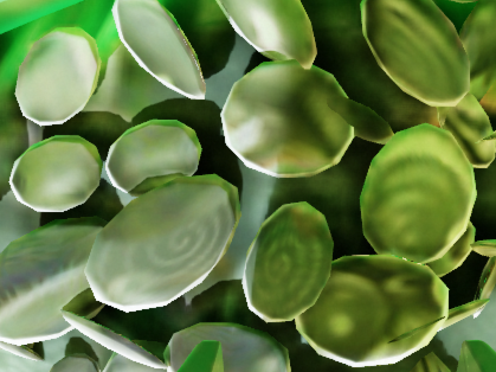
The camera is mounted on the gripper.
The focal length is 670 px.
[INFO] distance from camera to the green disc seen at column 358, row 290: 11 centimetres
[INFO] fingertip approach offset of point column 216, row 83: 3 centimetres
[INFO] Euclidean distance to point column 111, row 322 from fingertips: 5 centimetres
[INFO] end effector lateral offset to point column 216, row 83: Left: 2 centimetres
